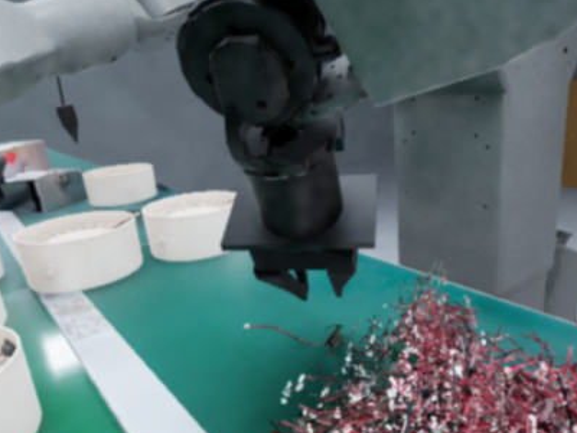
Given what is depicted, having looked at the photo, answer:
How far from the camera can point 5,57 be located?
0.594 metres

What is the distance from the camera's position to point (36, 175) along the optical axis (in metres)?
1.013

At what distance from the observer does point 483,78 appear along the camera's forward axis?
1.782 feet

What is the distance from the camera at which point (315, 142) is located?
10.66 inches

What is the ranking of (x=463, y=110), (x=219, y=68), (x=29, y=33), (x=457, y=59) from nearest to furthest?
(x=457, y=59) → (x=219, y=68) → (x=463, y=110) → (x=29, y=33)

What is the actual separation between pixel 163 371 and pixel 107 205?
2.292 ft

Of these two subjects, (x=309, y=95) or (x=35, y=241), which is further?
(x=35, y=241)

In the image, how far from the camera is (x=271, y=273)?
333 millimetres

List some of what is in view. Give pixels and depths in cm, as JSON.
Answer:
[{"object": "white housing", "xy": [93, 246], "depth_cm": 59.6}]

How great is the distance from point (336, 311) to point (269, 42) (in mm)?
314

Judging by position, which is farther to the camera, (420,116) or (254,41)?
(420,116)

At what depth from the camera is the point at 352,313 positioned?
1.517 ft

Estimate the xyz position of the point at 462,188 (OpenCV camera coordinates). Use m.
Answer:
(0.233, -0.037, 0.617)

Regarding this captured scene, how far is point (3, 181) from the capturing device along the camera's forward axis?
105.8 cm

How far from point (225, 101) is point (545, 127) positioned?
1.705 feet

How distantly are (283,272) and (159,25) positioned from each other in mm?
620

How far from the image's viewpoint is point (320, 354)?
1.316ft

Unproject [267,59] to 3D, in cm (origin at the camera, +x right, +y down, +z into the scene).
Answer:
(-0.8, -6.8, 21.5)
